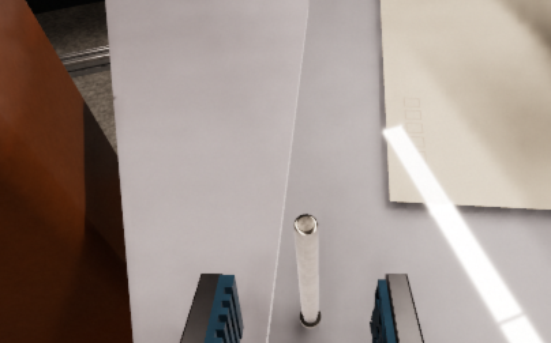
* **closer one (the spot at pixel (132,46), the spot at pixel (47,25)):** the spot at pixel (132,46)
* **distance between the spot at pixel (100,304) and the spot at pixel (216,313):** 273 mm
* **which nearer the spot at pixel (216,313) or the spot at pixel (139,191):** the spot at pixel (216,313)
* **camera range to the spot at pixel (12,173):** 222 mm
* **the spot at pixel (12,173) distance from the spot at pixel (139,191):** 70 mm
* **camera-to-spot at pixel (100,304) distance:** 343 mm
